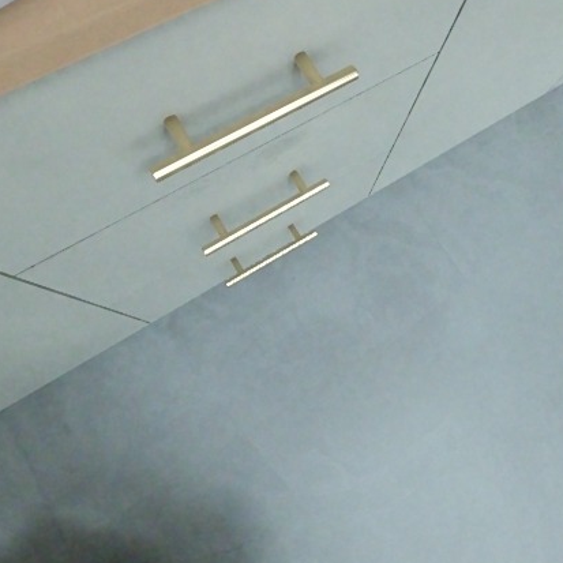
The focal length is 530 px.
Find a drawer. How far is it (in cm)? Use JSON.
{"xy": [157, 246], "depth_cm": 52.7}
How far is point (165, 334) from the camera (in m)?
0.925
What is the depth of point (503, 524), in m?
0.899
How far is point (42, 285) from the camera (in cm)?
45.1
